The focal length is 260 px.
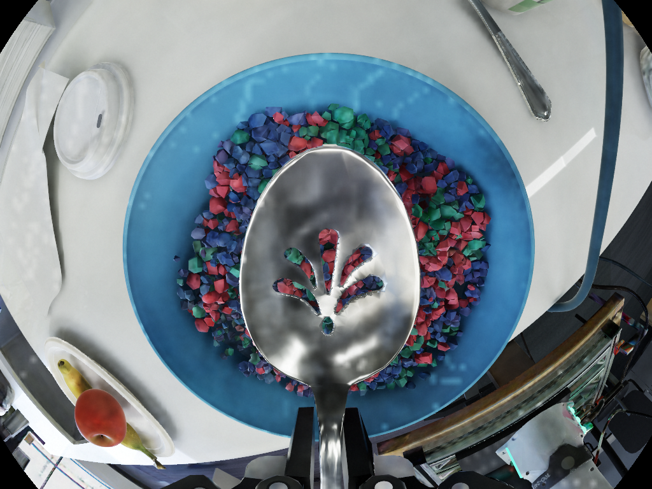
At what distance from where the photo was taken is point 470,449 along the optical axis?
0.312 m

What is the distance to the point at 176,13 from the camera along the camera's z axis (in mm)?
104

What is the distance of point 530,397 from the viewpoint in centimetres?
31.3

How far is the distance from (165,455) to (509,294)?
16.55 inches

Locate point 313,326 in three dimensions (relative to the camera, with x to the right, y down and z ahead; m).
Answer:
(-0.004, 0.027, 0.081)

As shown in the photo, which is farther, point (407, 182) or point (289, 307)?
point (407, 182)

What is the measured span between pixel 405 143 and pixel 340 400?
100 mm

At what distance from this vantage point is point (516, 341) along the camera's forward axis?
1240 mm

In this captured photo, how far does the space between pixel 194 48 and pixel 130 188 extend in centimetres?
10.3

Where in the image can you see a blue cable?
[596, 238]

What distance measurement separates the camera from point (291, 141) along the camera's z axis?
0.094 meters

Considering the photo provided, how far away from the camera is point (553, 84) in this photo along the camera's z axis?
113mm

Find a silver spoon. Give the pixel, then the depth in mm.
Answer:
(290,218), 61 mm

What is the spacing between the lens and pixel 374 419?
0.122 metres

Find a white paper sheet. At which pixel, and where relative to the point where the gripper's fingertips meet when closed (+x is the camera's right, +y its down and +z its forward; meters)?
(34,259), offset (-0.330, -0.055, 0.072)

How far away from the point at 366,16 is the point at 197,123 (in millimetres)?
119

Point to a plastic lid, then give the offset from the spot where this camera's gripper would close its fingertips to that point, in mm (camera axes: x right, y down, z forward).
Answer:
[76,130], offset (-182, -154, 27)

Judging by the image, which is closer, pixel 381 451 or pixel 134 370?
pixel 134 370

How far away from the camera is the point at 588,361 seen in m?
0.268

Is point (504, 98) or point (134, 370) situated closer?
point (504, 98)

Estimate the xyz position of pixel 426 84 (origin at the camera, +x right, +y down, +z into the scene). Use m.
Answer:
(0.032, -0.051, 0.067)
